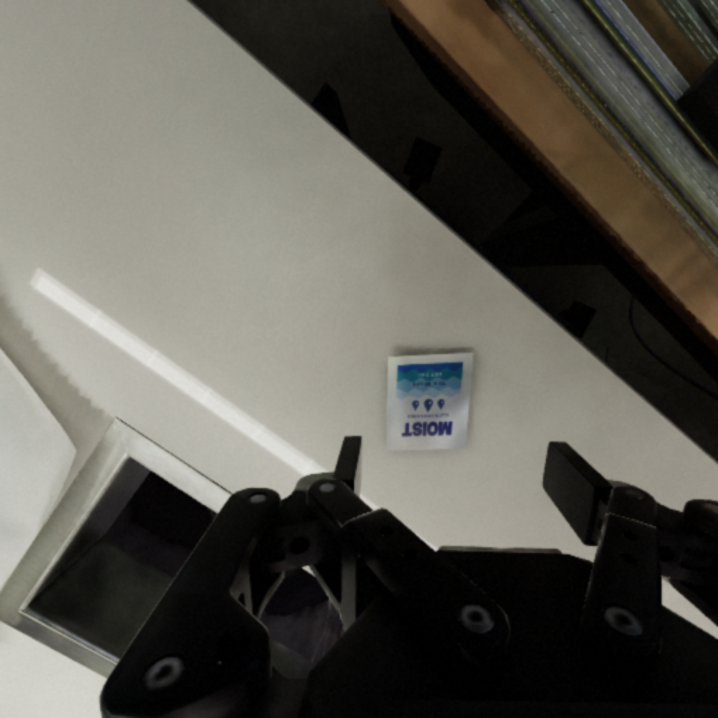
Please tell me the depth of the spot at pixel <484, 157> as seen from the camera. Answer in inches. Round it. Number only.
38
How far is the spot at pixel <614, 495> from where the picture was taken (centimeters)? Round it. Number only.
10
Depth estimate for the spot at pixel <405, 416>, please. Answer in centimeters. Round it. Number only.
22
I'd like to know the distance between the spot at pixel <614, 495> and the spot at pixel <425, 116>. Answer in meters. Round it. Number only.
1.07
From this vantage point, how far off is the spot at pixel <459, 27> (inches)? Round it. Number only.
10
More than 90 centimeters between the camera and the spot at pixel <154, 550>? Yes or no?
No.
